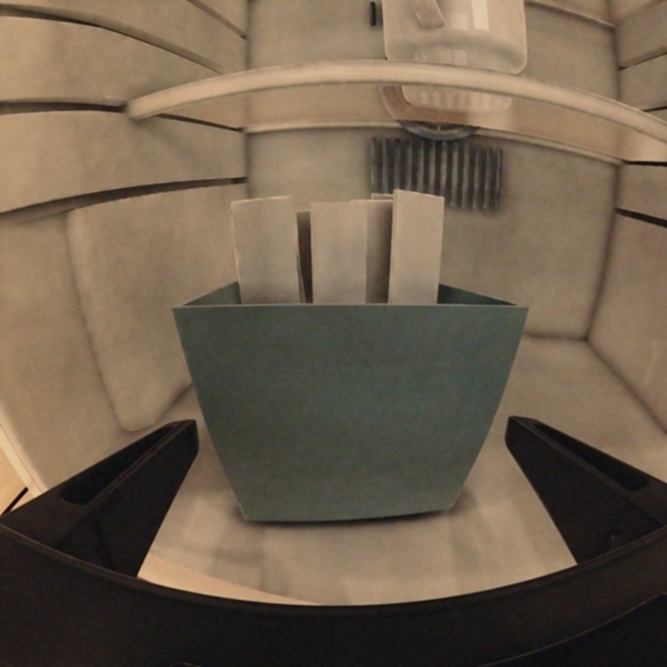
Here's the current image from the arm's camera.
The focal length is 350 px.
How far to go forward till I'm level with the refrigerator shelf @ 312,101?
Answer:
81 millimetres
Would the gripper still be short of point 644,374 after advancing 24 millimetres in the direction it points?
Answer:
yes
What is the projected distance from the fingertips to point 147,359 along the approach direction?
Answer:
52 millimetres
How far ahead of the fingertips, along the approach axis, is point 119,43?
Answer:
20 millimetres
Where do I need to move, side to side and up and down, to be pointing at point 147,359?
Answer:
97 millimetres left / 8 millimetres up
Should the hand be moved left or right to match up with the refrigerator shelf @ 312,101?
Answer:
left
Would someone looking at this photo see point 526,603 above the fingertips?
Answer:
no
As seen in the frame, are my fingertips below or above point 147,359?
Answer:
below
